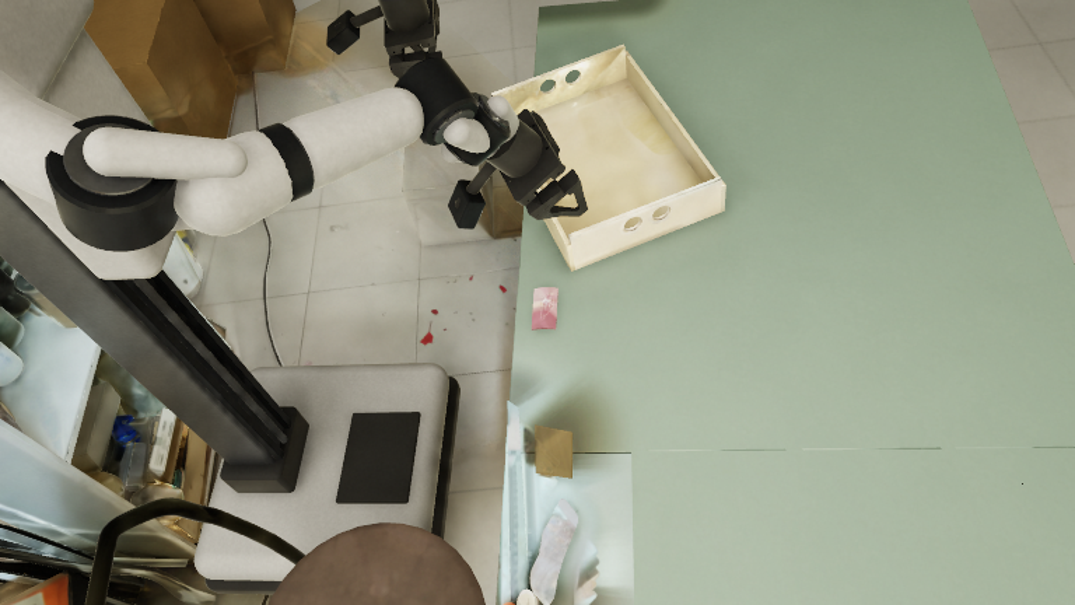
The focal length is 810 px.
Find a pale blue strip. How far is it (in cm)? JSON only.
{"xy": [515, 488], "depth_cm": 93.5}
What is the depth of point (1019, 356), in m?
0.948
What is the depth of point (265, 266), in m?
2.250
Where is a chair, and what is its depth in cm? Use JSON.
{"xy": [357, 553], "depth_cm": 127.6}
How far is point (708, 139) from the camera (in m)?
1.206
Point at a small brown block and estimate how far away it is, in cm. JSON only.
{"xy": [557, 462], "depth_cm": 94.6}
